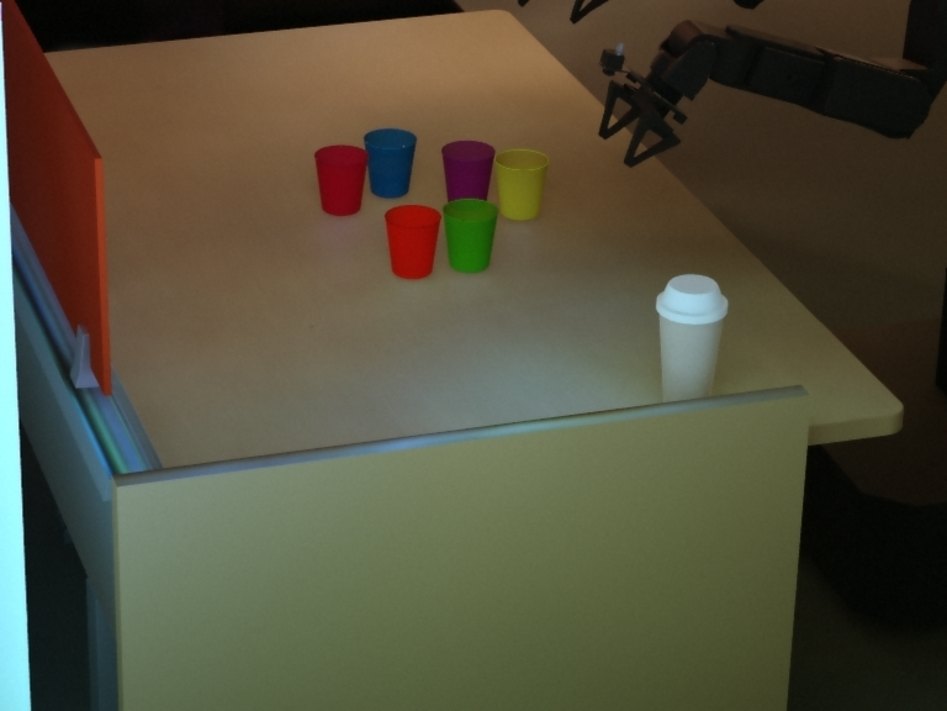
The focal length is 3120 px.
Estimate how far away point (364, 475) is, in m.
3.63
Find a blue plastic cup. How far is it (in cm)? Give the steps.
Position in the image: (386, 166)
Endpoints: (390, 128), (390, 198)
Span in pixels = 198 − 128 = 70 px
Physical span ≈ 10.5 cm
Depth = focal length × physical span ÷ span in pixels = 3120 × 10.5 ÷ 70 = 468.0 cm
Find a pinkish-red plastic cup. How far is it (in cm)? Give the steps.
Position in the image: (334, 185)
Endpoints: (341, 144), (341, 216)
Span in pixels = 216 − 144 = 72 px
Physical span ≈ 10.5 cm
Depth = focal length × physical span ÷ span in pixels = 3120 × 10.5 ÷ 72 = 455.0 cm
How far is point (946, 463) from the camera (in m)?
4.83
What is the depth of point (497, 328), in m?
4.08
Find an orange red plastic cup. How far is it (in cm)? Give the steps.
Position in the image: (418, 257)
Endpoints: (413, 204), (413, 278)
Span in pixels = 278 − 204 = 74 px
Physical span ≈ 10.4 cm
Depth = focal length × physical span ÷ span in pixels = 3120 × 10.4 ÷ 74 = 438.5 cm
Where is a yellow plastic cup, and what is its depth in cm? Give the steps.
Position in the image: (527, 193)
Endpoints: (521, 149), (521, 220)
Span in pixels = 220 − 149 = 71 px
Physical span ≈ 10.5 cm
Depth = focal length × physical span ÷ span in pixels = 3120 × 10.5 ÷ 71 = 461.4 cm
